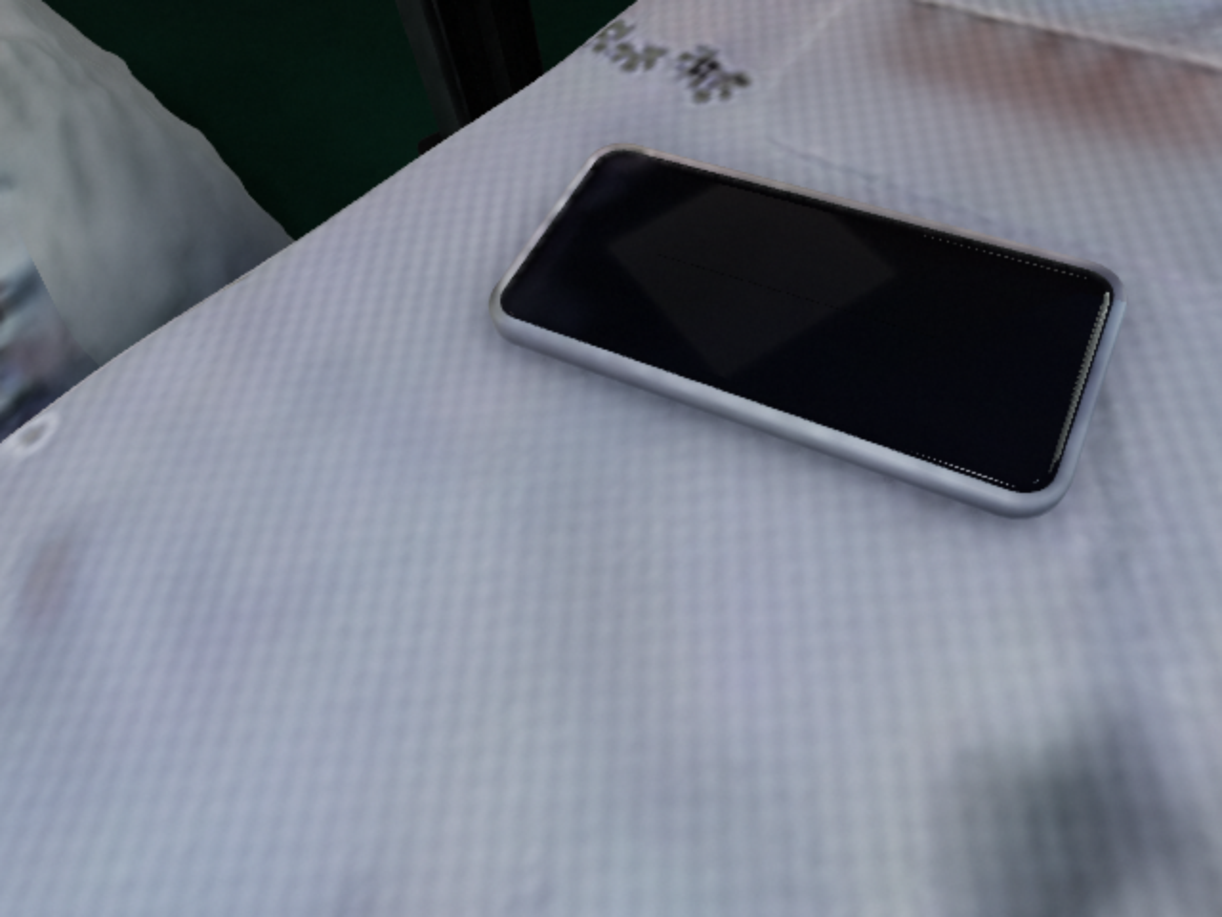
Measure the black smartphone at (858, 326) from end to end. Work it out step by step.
Actual size ≈ 15.8 cm
Endpoints: (542, 221), (1095, 405)
Size in pixels = √((1095 - 542)² + (405 - 221)²) = 583 px
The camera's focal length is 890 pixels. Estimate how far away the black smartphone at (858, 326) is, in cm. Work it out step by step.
Depth = focal length × actual size / size in pixels = 890 × 15.8 / 583 = 24.1 cm
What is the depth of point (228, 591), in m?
0.226
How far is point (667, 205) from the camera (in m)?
0.264
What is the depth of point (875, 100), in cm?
29.4
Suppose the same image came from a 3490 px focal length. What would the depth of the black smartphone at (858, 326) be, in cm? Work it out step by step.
Depth = focal length × actual size / size in pixels = 3490 × 15.8 / 583 = 94.6 cm
